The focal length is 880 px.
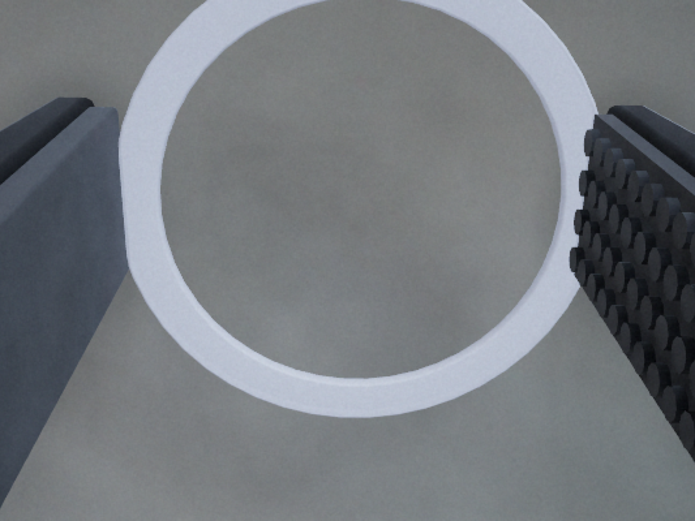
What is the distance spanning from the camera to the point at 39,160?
7.9cm

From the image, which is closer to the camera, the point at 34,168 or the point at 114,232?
the point at 34,168

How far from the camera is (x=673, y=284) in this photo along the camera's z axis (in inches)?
2.95

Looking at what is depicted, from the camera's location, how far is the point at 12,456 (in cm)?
6.7

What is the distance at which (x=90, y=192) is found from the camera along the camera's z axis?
8.9 cm

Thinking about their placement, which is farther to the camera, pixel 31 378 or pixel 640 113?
pixel 640 113

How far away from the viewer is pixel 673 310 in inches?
3.05

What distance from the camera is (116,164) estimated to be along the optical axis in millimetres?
100

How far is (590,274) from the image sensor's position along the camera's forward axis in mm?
100

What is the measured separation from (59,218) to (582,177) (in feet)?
0.192

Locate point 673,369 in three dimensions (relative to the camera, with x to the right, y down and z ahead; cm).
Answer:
(2.9, 1.0, 7.7)

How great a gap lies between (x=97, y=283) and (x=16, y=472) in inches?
1.08

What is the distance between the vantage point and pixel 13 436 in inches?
2.66

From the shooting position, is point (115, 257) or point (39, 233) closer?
point (39, 233)

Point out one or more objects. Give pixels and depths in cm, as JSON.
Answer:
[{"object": "white ring", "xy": [228, 21], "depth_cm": 9.6}]

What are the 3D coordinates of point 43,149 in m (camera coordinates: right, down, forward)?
(-0.029, -0.011, 0.083)
